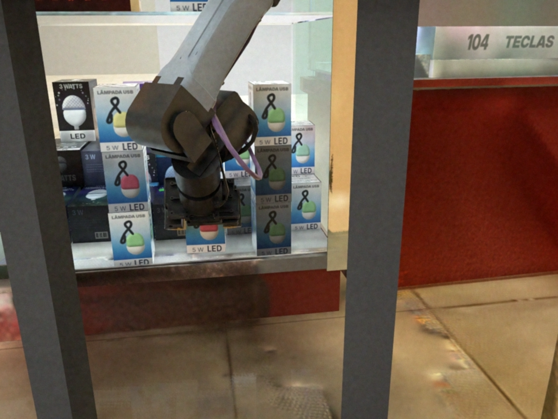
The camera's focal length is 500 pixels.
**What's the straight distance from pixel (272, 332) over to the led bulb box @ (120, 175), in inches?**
~13.4 in

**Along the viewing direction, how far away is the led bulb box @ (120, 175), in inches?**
Close to 30.1 in.

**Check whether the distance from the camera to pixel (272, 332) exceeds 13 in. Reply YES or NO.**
YES

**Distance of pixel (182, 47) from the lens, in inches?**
Pixel (182, 47) sits about 22.9 in away.

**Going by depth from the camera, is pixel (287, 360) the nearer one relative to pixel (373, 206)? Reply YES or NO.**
NO

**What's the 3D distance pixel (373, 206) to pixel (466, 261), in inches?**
~25.1 in

